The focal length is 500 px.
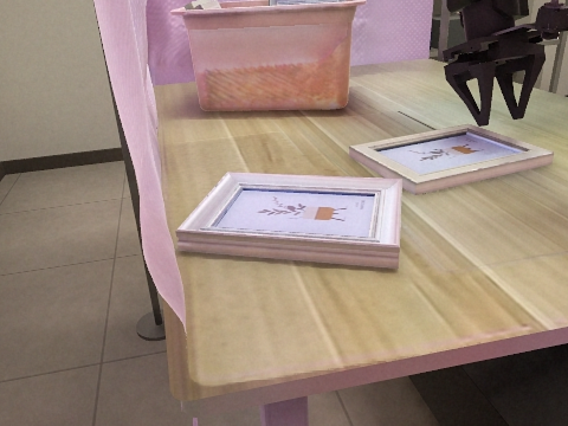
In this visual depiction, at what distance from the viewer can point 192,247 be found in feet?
1.46

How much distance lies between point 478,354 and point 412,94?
704mm

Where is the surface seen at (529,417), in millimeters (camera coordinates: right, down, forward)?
(424, 353, 877)

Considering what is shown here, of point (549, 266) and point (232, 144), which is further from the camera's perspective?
point (232, 144)

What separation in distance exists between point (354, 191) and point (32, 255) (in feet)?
5.96

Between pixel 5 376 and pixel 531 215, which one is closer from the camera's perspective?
pixel 531 215

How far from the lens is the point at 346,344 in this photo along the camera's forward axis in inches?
12.98

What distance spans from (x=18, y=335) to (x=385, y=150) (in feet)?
4.48

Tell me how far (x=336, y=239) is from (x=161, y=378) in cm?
106.3

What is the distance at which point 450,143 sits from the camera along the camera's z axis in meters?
0.66

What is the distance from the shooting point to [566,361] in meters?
0.99

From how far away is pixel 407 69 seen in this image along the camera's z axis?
3.885 feet

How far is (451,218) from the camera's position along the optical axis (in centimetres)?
48.7

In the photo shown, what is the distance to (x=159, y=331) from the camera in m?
1.49

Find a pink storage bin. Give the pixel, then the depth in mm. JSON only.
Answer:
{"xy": [301, 68], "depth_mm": 847}

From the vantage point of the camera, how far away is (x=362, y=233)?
44.4 cm

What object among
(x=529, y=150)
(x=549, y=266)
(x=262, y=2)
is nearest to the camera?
(x=549, y=266)

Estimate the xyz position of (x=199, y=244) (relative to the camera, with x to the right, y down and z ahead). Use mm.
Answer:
(-76, 28, 443)
